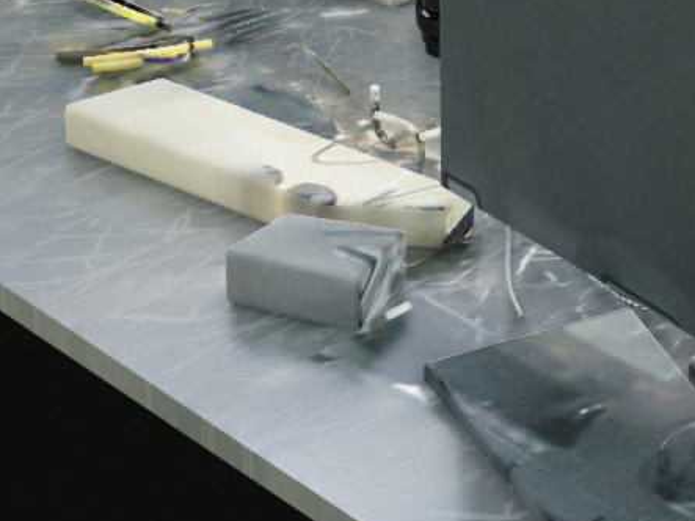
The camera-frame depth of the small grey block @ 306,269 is 3.79 m.
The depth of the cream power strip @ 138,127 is 3.99 m.
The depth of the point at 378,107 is 3.98 m.
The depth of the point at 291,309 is 3.81 m.
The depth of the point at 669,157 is 3.58 m.
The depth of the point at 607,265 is 3.67 m.
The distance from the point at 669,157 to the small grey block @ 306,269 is 0.31 m.
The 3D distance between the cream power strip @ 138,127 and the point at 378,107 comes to 0.16 m.
